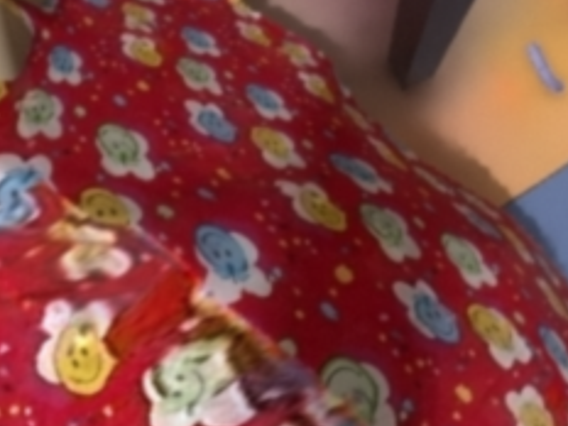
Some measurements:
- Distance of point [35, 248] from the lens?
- 22.9 centimeters
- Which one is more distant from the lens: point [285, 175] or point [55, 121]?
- point [285, 175]
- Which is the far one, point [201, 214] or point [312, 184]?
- point [312, 184]
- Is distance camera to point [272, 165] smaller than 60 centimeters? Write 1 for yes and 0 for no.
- 1
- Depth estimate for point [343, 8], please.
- 66.3 centimeters
